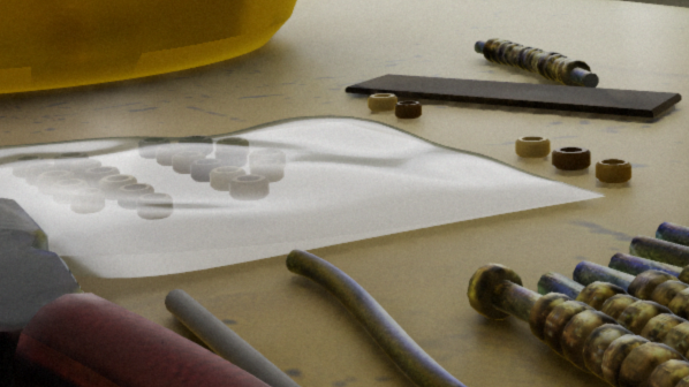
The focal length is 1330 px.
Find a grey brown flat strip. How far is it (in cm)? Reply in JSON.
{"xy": [644, 108], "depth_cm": 27.8}
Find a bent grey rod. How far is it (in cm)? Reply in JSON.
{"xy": [404, 356], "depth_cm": 14.7}
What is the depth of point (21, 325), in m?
0.141
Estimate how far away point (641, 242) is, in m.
0.178
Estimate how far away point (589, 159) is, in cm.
23.8
